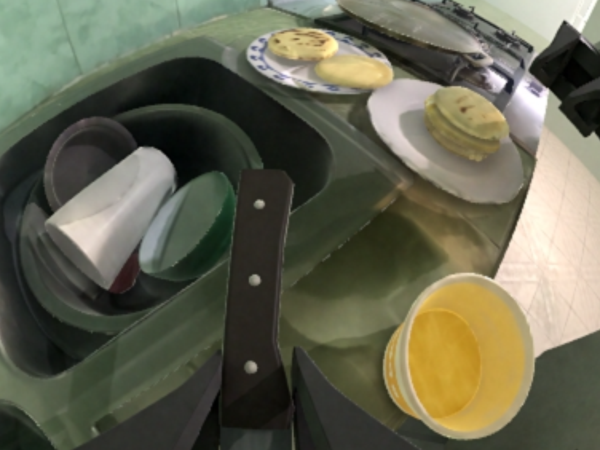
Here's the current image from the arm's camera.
which one is more distant the white plate located at (406, 142) or the dark handled knife located at (264, 383)
the white plate
Give me the range from the camera to the white container located at (107, 240). Roughly is fine.
0.29 m
how far away is the yellow flatbread located at (465, 153) from the camera in this shot
Roughly is fine.
0.31 m
Distance of the white plate located at (406, 142) relative to the spot at (83, 315)? Roughly is fine.
0.38 m
The spot at (227, 217) nearer to the lens than the spot at (438, 23)? (Y/N)
Y
closer one? the spot at (383, 130) / the spot at (83, 315)
the spot at (83, 315)
